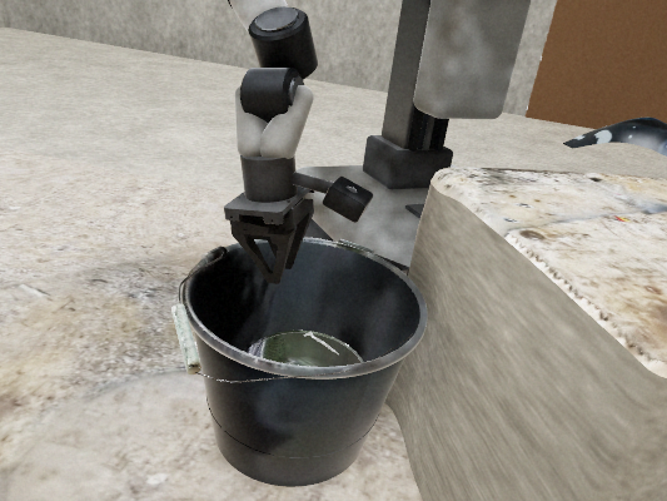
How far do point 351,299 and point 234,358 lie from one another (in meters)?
0.283

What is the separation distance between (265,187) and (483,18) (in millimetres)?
575

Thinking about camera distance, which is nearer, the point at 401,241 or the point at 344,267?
the point at 344,267

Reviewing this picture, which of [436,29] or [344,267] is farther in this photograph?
[436,29]

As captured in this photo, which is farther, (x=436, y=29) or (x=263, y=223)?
(x=436, y=29)

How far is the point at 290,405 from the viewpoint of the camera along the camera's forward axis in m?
0.545

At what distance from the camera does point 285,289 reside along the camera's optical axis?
0.778 meters

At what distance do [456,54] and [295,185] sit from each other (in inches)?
19.34

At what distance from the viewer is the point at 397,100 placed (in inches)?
42.88

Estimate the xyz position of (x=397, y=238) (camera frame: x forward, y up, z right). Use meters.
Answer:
(0.885, 0.020, 0.109)

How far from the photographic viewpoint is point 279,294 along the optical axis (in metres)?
0.778

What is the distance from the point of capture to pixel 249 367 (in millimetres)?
526

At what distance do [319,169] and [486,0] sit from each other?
48.2 centimetres

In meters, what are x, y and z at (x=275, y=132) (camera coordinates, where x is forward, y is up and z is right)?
(0.525, 0.119, -0.058)

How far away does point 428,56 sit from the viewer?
3.043 ft

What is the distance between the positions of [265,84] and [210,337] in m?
0.259

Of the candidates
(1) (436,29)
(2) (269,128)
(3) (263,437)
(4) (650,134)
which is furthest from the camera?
(1) (436,29)

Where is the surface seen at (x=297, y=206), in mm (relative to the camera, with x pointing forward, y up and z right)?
(558, 47, -39)

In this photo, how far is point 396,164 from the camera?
107.9 cm

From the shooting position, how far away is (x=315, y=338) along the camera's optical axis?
0.734 m

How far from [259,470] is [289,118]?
411mm

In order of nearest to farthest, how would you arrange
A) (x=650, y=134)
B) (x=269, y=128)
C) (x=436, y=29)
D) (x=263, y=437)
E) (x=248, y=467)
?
(x=269, y=128), (x=263, y=437), (x=248, y=467), (x=650, y=134), (x=436, y=29)

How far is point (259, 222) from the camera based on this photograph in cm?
55.5
